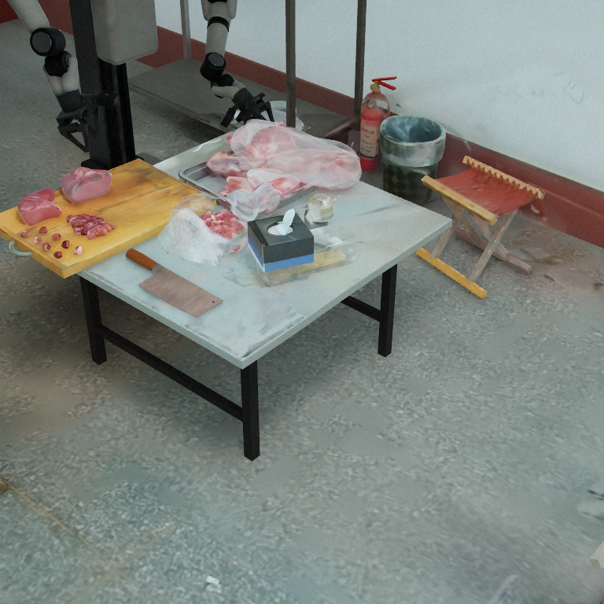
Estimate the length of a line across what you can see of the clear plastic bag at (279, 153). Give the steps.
Physical span ≈ 34.1 cm
Endpoints: (235, 155), (355, 152)
Span in the image = √((355 − 235)² + (155 − 152)²) = 120 px
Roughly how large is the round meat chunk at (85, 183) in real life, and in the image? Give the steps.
Physical span ≈ 13.1 cm
Endpoints: (63, 191), (111, 174)
Span in the image = √((111 − 63)² + (191 − 174)²) = 51 px
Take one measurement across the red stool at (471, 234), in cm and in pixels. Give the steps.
Physical span ≈ 37.5 cm
Endpoints: (451, 278), (501, 171)
Span in the image = √((501 − 451)² + (278 − 171)²) = 118 px
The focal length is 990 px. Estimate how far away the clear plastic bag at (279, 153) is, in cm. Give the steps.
Distance = focal length × physical span ÷ span in the image = 990 × 34.1 ÷ 120 = 281.3 cm
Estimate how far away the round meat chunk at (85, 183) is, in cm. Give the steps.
Distance = focal length × physical span ÷ span in the image = 990 × 13.1 ÷ 51 = 254.3 cm
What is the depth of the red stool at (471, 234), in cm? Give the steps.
Distance = focal length × physical span ÷ span in the image = 990 × 37.5 ÷ 118 = 314.6 cm
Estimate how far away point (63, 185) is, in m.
2.552
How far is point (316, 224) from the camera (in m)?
2.452
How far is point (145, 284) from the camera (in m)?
2.307
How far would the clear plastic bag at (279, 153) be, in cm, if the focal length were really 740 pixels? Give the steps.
Distance = focal length × physical span ÷ span in the image = 740 × 34.1 ÷ 120 = 210.3 cm
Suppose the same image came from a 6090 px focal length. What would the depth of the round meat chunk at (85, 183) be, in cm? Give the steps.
Distance = focal length × physical span ÷ span in the image = 6090 × 13.1 ÷ 51 = 1564.3 cm
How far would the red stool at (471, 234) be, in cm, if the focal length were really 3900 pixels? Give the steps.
Distance = focal length × physical span ÷ span in the image = 3900 × 37.5 ÷ 118 = 1239.4 cm
